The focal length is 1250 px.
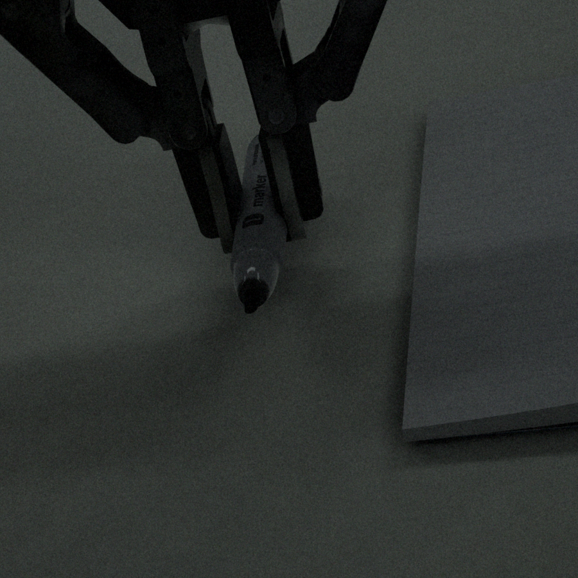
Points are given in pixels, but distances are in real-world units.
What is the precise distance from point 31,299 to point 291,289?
0.099 metres

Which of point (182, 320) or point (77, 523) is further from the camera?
point (182, 320)

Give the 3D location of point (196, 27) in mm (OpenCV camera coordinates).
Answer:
(-28, -78, 373)

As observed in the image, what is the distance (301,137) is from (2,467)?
0.135m

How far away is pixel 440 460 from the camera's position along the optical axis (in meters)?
0.307

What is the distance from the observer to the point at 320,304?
0.391 metres

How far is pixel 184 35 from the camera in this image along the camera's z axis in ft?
1.231

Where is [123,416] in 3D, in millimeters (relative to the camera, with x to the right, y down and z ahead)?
(-47, 37, 358)

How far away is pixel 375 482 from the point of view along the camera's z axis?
0.305 metres

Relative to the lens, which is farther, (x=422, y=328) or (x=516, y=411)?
(x=422, y=328)

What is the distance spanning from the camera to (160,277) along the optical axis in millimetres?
434

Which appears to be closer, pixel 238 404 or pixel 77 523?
pixel 77 523

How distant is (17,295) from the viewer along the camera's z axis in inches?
17.59

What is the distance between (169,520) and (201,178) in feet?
0.420

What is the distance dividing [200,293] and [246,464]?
10.4 centimetres

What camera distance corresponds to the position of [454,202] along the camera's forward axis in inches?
16.31

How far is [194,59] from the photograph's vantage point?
1.256ft

